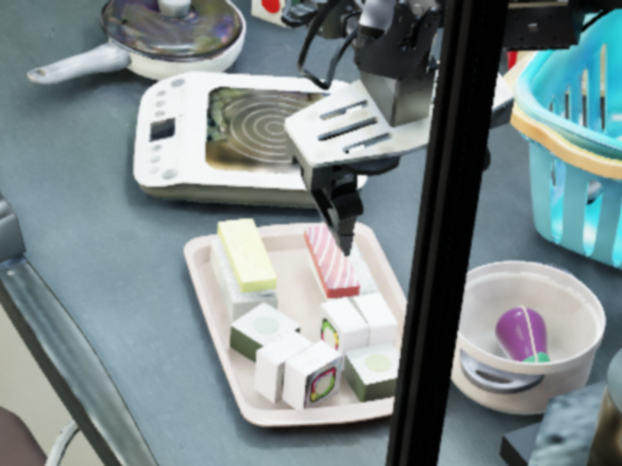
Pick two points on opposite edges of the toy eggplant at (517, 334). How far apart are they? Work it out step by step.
Actual size ≈ 3.8 cm
Endpoints: (496, 336), (548, 333)
Apparent size = √((548 − 496)² + (336 − 333)²) = 52 px
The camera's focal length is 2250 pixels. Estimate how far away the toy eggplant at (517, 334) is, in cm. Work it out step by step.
Distance = focal length × actual size / apparent size = 2250 × 3.8 / 52 = 164.4 cm
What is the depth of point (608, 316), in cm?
172.0
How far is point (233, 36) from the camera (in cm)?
189.1
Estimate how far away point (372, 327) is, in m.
1.623
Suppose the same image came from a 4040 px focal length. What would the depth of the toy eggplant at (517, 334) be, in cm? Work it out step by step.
Distance = focal length × actual size / apparent size = 4040 × 3.8 / 52 = 295.2 cm
